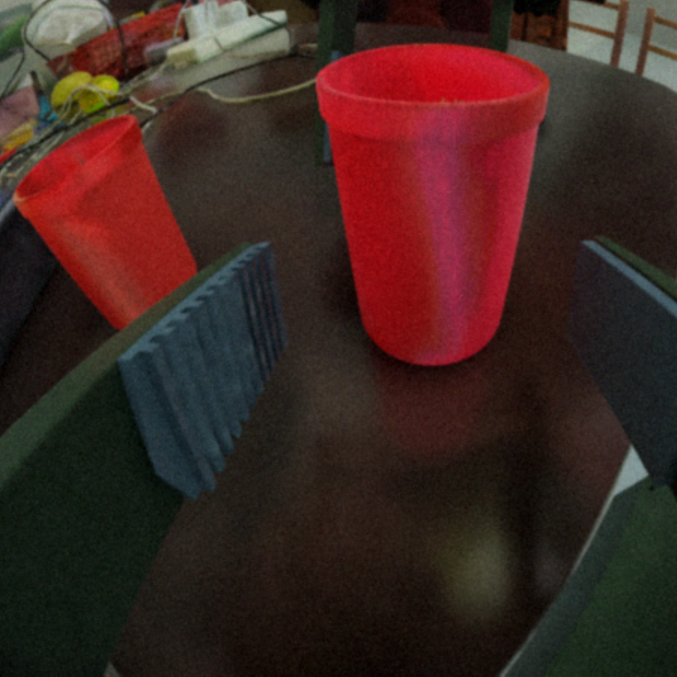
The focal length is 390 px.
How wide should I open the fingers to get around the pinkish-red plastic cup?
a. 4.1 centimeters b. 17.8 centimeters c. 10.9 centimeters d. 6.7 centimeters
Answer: a. 4.1 centimeters
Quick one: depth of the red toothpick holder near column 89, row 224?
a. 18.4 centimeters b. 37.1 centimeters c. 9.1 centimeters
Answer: c. 9.1 centimeters
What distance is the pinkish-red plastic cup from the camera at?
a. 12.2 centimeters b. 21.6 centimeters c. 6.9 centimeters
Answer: c. 6.9 centimeters
